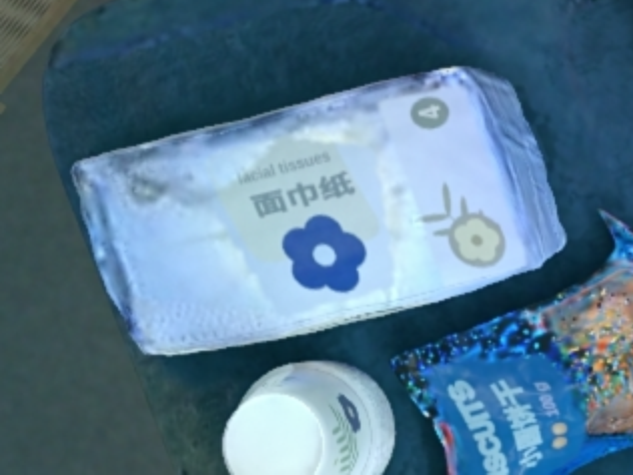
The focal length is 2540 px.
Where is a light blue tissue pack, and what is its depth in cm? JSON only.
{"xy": [449, 199], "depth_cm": 126.7}
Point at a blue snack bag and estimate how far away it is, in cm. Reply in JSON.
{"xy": [613, 373], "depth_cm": 129.2}
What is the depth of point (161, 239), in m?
1.264
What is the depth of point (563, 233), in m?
1.343
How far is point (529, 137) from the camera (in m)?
1.334
